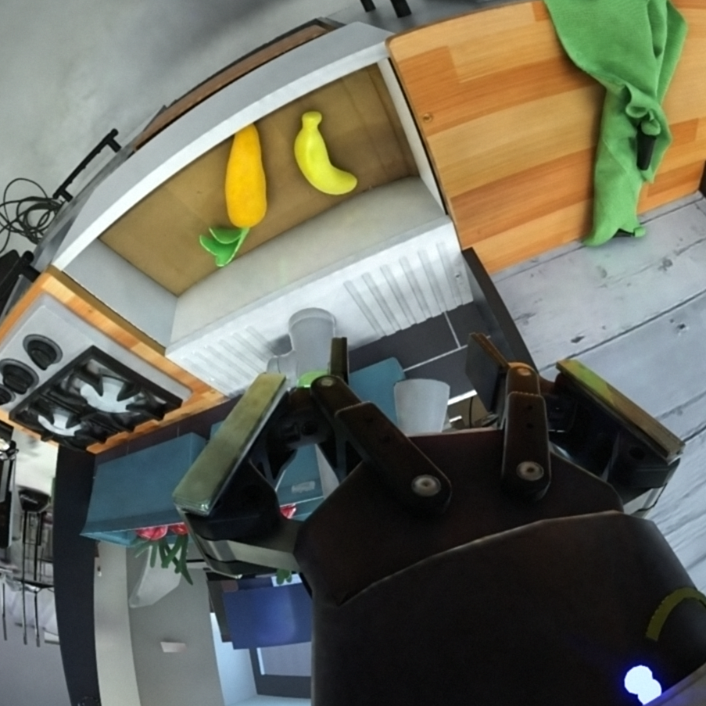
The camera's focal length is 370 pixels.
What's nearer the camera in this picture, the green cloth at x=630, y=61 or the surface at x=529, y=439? It's the surface at x=529, y=439.
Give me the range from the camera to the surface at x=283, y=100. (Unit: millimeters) Looks like 199 millimeters.
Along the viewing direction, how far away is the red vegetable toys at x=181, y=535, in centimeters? Close to 38.2 centimeters.
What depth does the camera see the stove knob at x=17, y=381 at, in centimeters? The camera is 30.4 centimeters from the stove knob at x=17, y=381.
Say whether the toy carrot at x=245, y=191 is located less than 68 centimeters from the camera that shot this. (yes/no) Yes
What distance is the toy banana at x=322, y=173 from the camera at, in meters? Around 0.297 meters.
